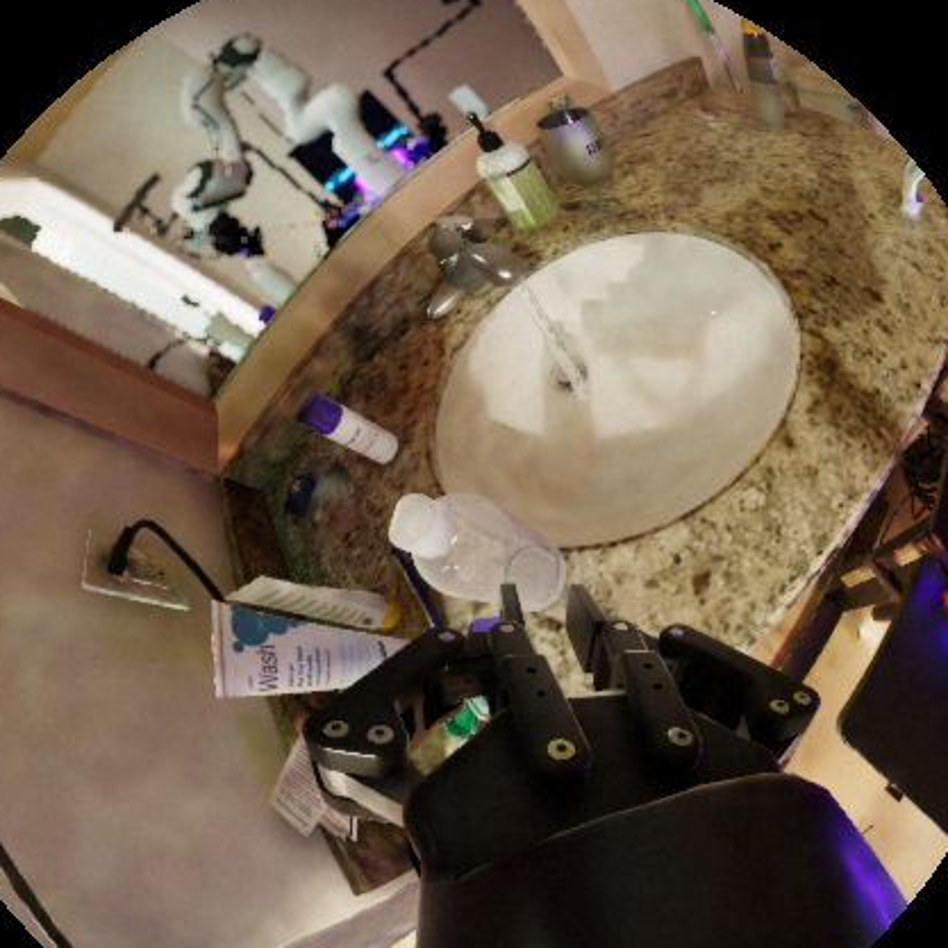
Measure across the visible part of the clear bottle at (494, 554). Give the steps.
True size ~ 5.0 cm
Opposite edges: (474, 599), (512, 516)
Size in the image = sqrt((512 - 474)**2 + (599 - 516)**2) = 91 px
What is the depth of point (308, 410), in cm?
34.9
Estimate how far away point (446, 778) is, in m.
0.07
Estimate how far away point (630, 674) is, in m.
0.09
